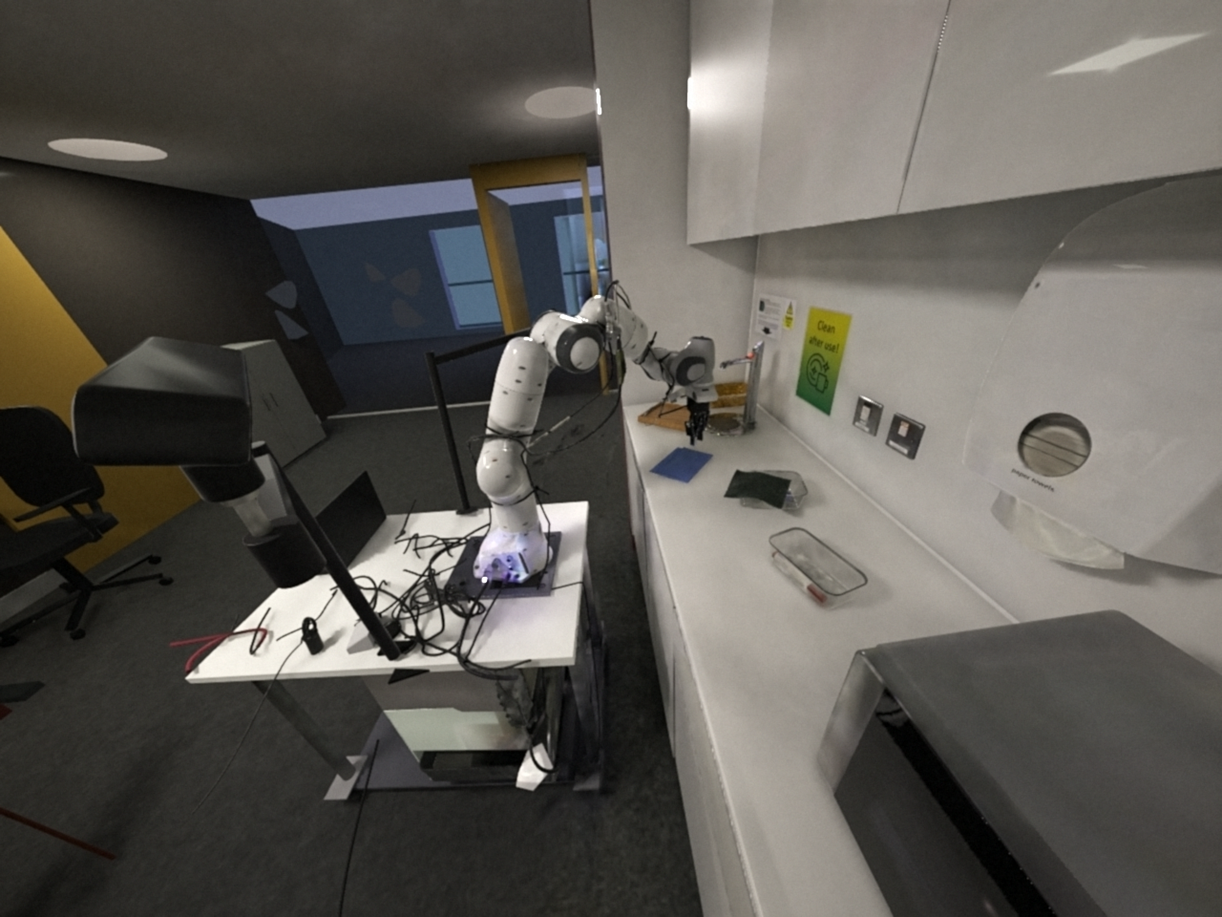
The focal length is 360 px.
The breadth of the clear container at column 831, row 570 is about 0.108 m.
